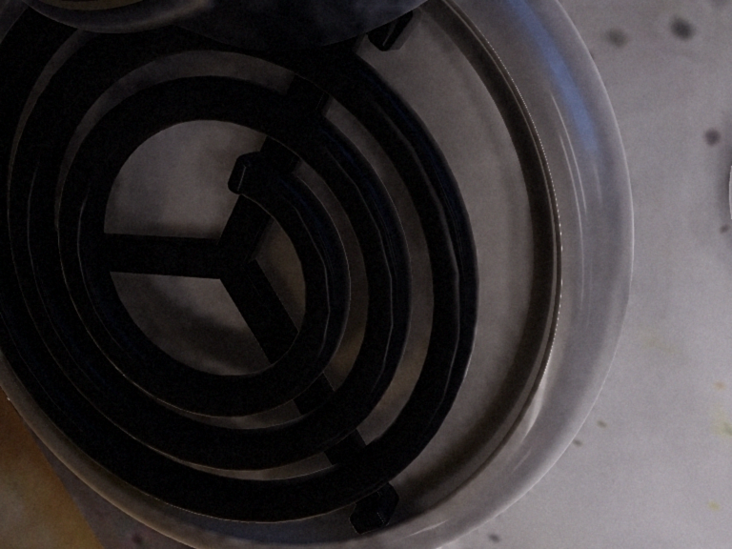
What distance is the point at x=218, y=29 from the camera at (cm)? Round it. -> Maybe 9 cm.
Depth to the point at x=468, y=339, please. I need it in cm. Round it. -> It's 12 cm away.
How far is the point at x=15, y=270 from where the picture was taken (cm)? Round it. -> About 14 cm from the camera.
